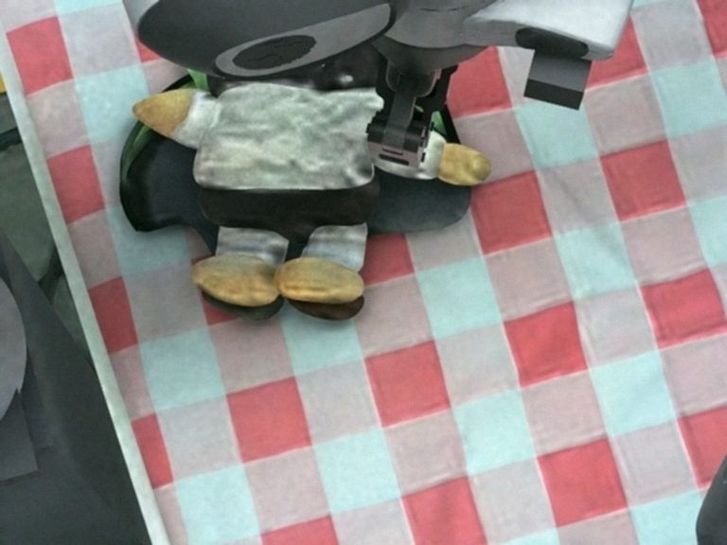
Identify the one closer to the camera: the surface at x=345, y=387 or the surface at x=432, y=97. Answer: The surface at x=432, y=97.
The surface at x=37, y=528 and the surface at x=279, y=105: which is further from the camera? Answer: The surface at x=37, y=528.
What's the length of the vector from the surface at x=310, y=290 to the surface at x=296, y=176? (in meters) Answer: 0.06 meters.
